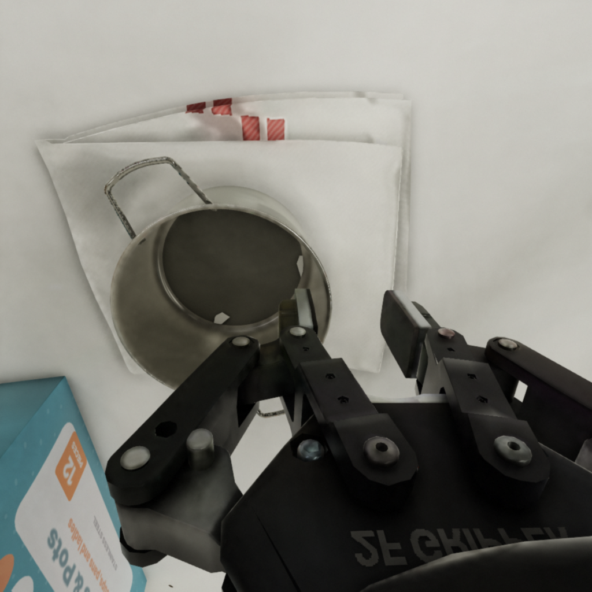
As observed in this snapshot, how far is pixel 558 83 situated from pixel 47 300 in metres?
0.318

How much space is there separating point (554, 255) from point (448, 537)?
9.50 inches

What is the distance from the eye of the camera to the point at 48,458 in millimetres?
221

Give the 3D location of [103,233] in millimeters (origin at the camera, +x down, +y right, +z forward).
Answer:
(-33, -102, 200)

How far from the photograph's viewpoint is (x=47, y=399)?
232 millimetres

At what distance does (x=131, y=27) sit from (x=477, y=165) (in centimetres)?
19.5

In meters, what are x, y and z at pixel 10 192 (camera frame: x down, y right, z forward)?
(-0.056, -0.154, 0.205)

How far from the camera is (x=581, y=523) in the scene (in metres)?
0.069

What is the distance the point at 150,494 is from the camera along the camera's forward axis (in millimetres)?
73

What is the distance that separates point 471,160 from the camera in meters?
0.219

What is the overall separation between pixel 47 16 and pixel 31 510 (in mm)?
247

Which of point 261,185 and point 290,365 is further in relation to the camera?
point 261,185

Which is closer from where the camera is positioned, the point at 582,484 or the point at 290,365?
the point at 582,484

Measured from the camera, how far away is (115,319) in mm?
157

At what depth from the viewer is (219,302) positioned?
226mm

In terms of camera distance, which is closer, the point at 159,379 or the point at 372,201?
the point at 159,379

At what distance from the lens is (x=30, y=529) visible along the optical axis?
7.89 inches

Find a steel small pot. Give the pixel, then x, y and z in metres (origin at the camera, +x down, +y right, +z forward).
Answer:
(178, 270), at (-0.014, -0.067, 0.216)
